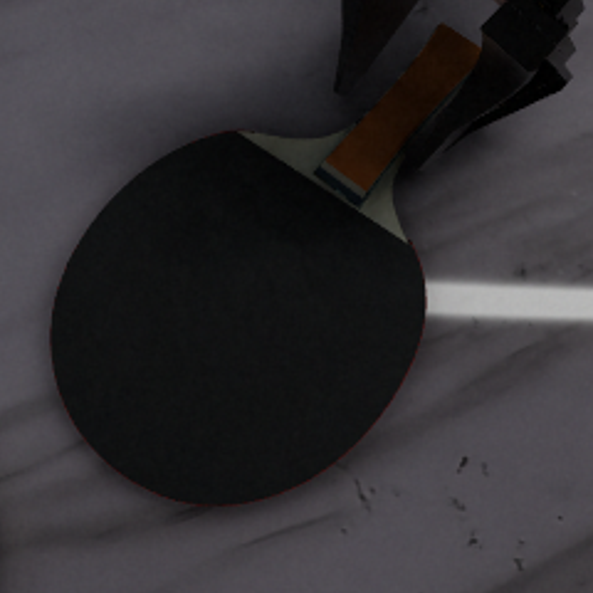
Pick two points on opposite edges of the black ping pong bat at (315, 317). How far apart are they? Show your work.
True span ≈ 14.3 cm
Edge pixels: (227, 131), (369, 429)
Span in pixels = √((369 − 227)² + (429 − 131)²) = 330 px
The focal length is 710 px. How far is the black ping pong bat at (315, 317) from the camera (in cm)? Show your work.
Distance from the camera = focal length × true span / span in pixels = 710 × 14.3 / 330 = 30.8 cm
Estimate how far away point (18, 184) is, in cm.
31.3
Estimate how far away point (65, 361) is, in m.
0.279
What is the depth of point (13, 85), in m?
0.332
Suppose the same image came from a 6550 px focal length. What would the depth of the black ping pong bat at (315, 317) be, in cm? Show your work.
Distance from the camera = focal length × true span / span in pixels = 6550 × 14.3 / 330 = 283.8 cm
